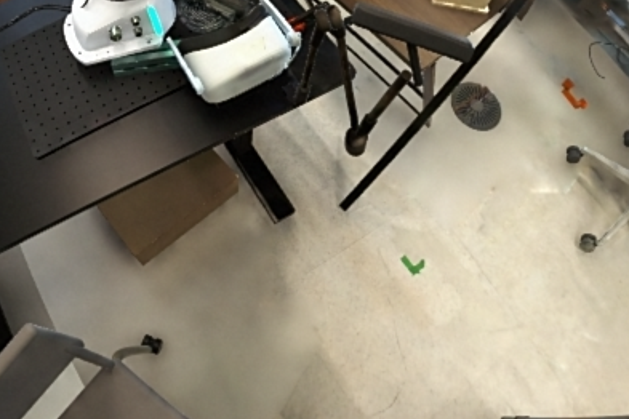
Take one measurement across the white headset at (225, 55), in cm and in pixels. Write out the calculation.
Actual size ≈ 19.6 cm
Endpoints: (185, 74), (289, 26)
Apparent size = √((289 - 185)² + (74 - 26)²) = 115 px
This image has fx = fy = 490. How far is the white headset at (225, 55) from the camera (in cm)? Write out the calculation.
Distance from the camera = focal length × actual size / apparent size = 490 × 19.6 / 115 = 83.5 cm
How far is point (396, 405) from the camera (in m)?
1.308
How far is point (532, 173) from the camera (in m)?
1.720
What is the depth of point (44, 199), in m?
0.788
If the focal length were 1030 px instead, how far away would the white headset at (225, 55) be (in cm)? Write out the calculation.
Distance from the camera = focal length × actual size / apparent size = 1030 × 19.6 / 115 = 175.5 cm
